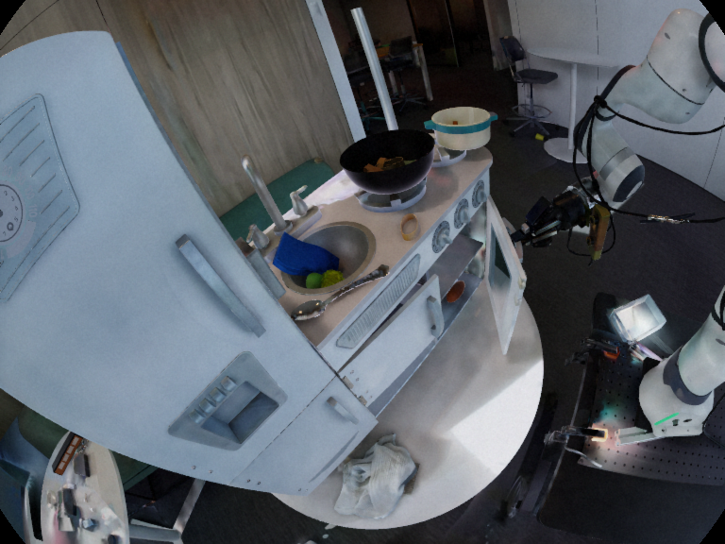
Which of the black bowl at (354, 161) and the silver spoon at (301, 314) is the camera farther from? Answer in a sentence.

The black bowl is further.

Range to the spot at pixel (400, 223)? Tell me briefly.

Roughly 485 millimeters.

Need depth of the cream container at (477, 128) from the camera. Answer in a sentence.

It's about 503 millimeters away.

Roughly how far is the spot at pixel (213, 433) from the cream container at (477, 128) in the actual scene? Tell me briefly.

roughly 651 millimeters

